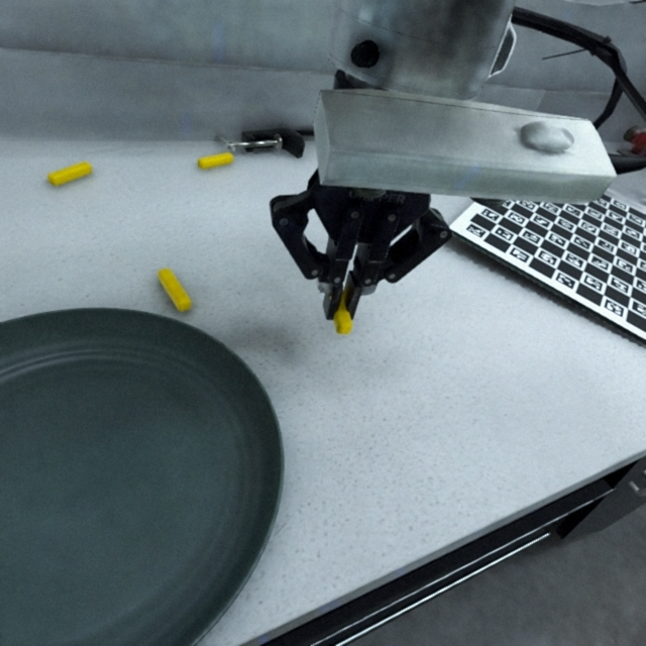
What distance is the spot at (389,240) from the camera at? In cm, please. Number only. 30.8
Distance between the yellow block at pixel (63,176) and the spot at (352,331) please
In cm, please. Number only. 37.9
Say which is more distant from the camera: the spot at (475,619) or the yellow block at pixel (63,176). spot at (475,619)
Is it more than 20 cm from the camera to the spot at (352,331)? yep
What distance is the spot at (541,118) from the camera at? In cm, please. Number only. 20.8
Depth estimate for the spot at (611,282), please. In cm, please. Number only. 56.1
